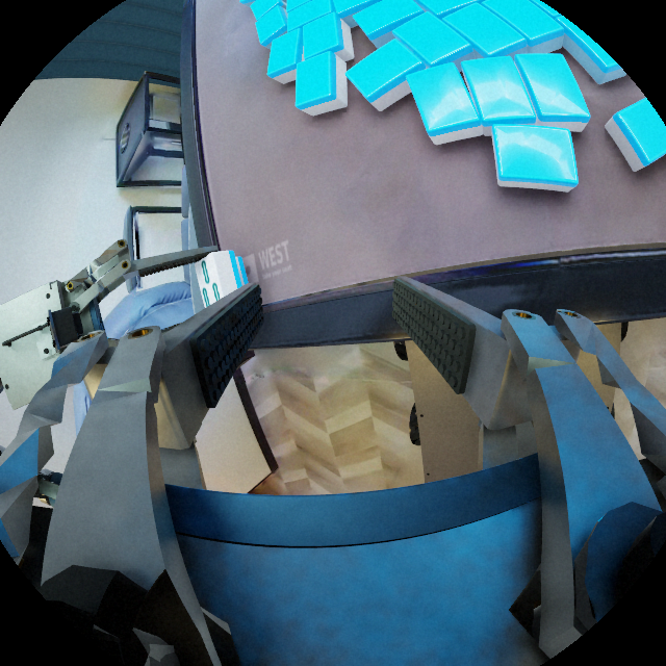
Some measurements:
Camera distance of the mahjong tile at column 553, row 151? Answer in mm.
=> About 91 millimetres.
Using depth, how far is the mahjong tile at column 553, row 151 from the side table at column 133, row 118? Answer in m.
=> Close to 1.574 metres.
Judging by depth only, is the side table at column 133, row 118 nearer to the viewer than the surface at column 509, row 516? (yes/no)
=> no
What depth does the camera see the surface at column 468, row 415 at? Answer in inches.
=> Close to 24.4 inches.
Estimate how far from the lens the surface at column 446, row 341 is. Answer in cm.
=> Estimated at 7.2 centimetres.
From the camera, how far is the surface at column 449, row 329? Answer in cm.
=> The camera is 7.2 centimetres from the surface at column 449, row 329.
